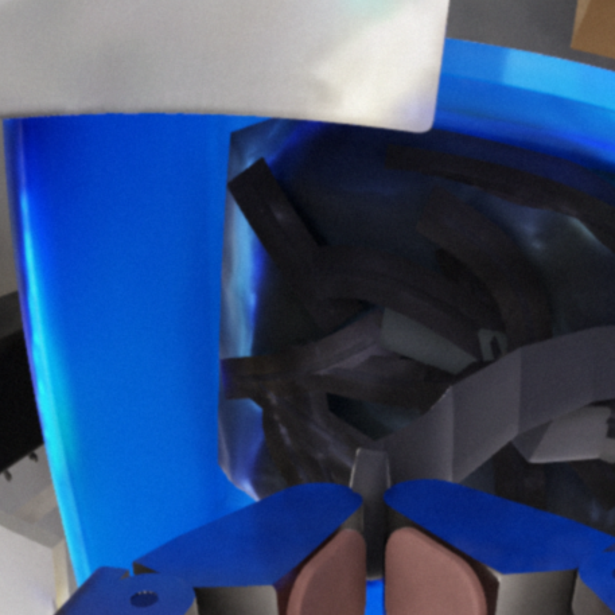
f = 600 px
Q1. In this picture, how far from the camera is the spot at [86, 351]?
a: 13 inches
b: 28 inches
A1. a

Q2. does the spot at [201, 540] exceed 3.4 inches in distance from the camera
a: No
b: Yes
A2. b

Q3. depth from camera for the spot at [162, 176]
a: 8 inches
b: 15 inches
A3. b

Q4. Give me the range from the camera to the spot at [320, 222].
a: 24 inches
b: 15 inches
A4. b

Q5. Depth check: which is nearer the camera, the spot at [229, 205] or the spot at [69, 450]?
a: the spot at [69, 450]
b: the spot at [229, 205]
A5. a

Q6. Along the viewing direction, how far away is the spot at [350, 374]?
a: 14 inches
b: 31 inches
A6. a

